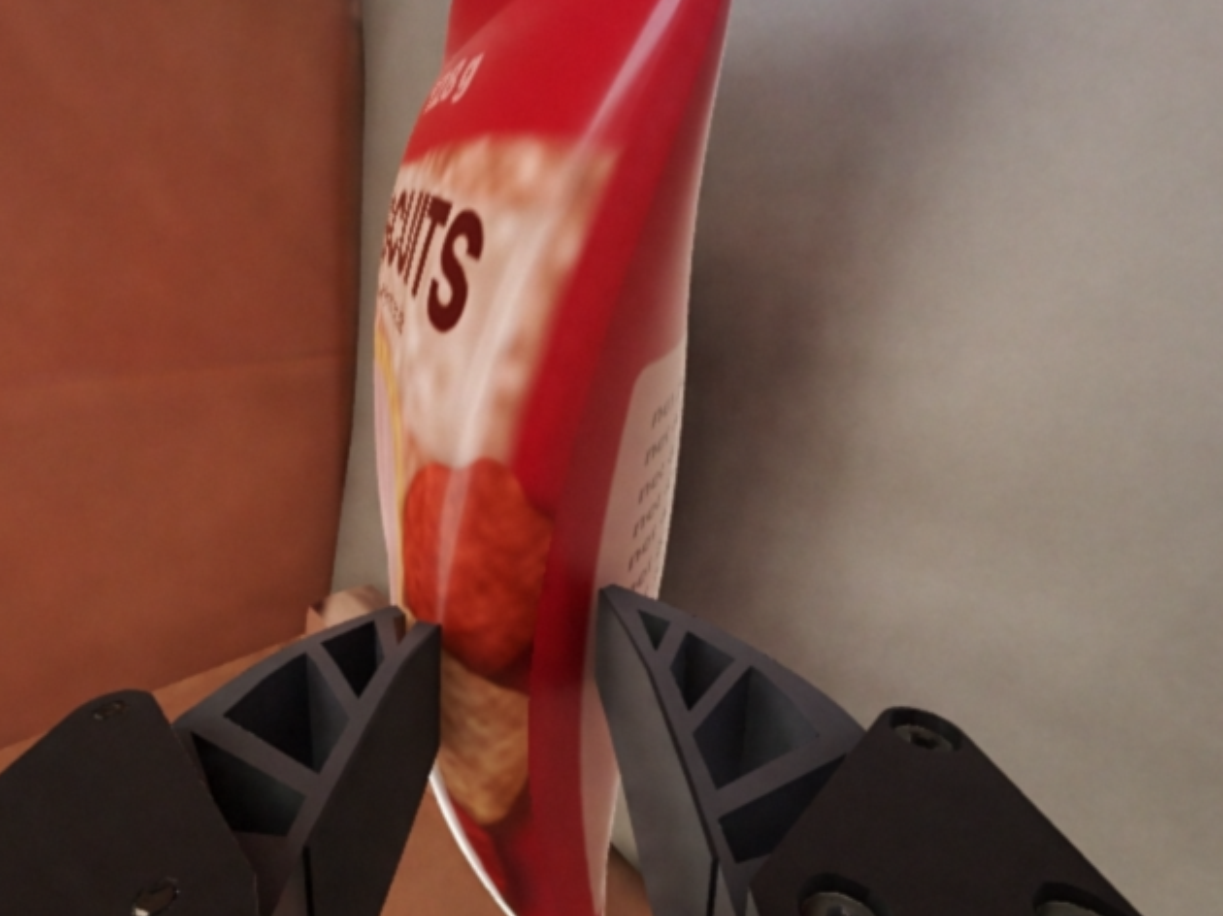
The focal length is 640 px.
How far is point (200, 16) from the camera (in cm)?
21.1
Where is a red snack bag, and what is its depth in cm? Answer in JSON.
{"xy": [593, 195], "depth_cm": 8.4}
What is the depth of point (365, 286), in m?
0.275
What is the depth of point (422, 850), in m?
0.219
